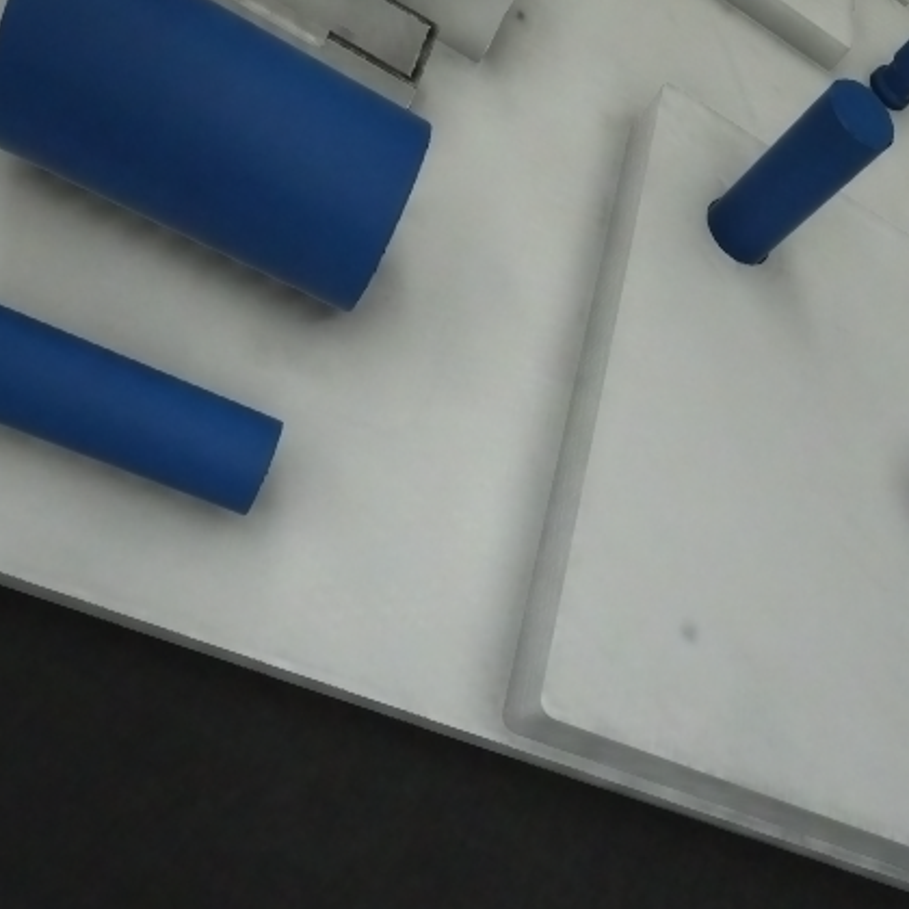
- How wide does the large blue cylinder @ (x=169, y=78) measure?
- 3.3 cm.
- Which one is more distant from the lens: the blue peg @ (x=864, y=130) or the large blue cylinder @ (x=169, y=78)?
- The blue peg.
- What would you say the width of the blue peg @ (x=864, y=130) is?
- 1.6 cm.
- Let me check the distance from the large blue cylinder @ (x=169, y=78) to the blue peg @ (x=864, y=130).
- 12.0 cm.
